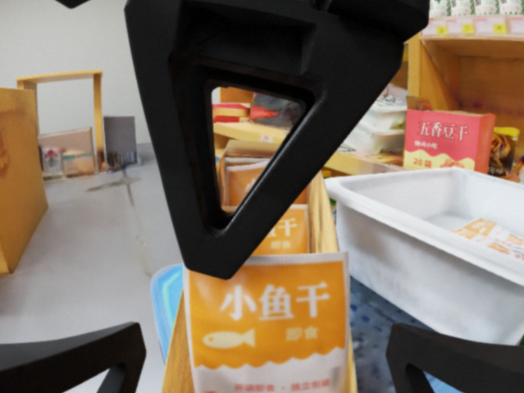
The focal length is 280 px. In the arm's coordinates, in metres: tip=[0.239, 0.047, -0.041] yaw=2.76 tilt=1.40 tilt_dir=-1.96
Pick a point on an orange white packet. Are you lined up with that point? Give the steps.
Orange white packet: at (510, 239)
Spot straight below the gripper: (265, 388)
Gap right in the image: about 0.324 m
Gap up in the image: about 0.181 m
Image right, in the arm's axes = (cos(yaw), sin(yaw)) = (cos(2.76), sin(2.76)) = (-0.928, 0.372)
Image up, in the arm's axes = (-sin(yaw), cos(yaw)) = (-0.372, -0.928)
Move = gap right * image right + gap up * image up = 0.324 * (-0.928, 0.372) + 0.181 * (-0.372, -0.928) = (-0.368, -0.047) m
Target = tip + move = (0.239, 0.047) + (-0.368, -0.047) = (-0.129, 0.000) m
Length of the move = sqrt((-0.368)^2 + (-0.047)^2) = 0.371 m
Lined up (within 0.02 m)? 0.371 >= 0.02, so no
